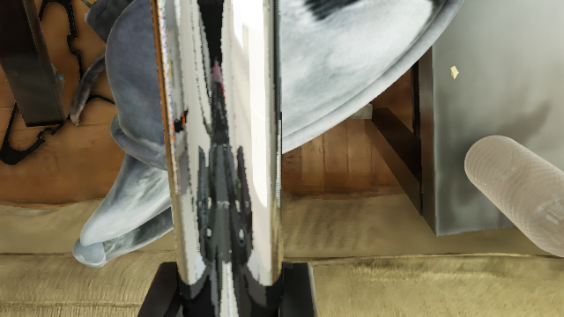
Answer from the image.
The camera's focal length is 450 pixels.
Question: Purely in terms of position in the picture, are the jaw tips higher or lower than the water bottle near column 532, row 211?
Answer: lower

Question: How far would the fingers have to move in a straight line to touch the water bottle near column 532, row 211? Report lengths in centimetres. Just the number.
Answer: 34.9

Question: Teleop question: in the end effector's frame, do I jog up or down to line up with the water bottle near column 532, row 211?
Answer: down

